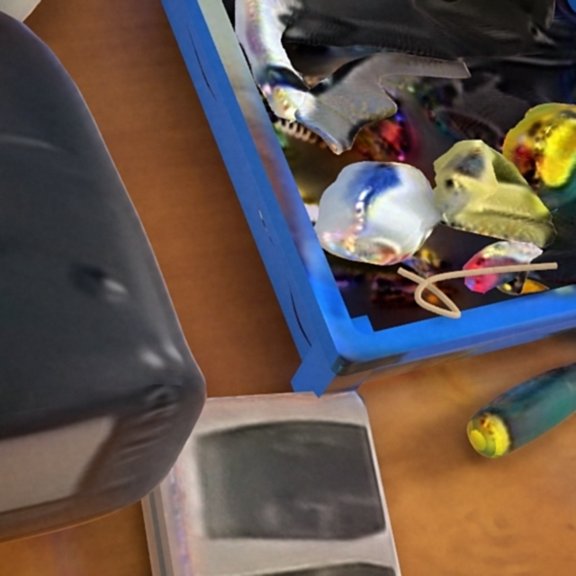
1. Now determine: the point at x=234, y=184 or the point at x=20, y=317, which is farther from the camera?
point at x=234, y=184
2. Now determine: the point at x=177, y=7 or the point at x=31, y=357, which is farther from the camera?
point at x=177, y=7
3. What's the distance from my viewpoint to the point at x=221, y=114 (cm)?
90.3
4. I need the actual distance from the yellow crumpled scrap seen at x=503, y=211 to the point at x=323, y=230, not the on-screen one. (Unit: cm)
8.2
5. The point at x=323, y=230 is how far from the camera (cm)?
82.4
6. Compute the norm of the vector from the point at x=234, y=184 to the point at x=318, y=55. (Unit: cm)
7.2
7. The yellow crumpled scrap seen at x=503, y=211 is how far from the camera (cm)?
84.4
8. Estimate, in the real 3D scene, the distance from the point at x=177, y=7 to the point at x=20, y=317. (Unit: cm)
31.1
